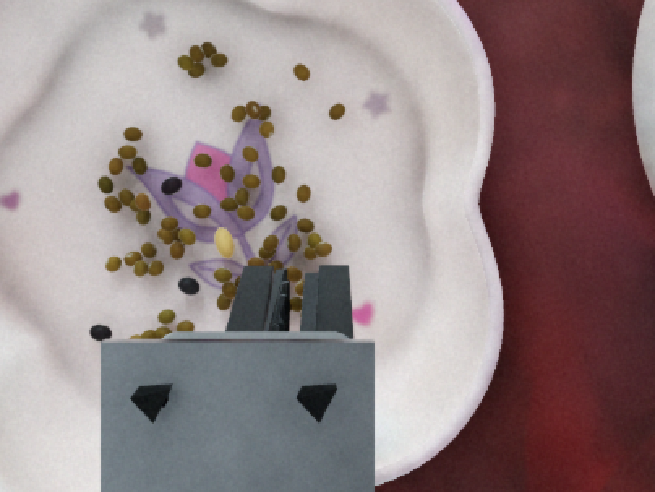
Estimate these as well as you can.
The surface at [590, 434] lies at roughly 23 centimeters from the camera.
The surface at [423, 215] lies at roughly 22 centimeters from the camera.
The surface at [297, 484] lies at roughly 9 centimeters from the camera.
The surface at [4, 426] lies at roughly 20 centimeters from the camera.
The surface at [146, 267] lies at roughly 22 centimeters from the camera.
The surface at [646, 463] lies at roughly 23 centimeters from the camera.
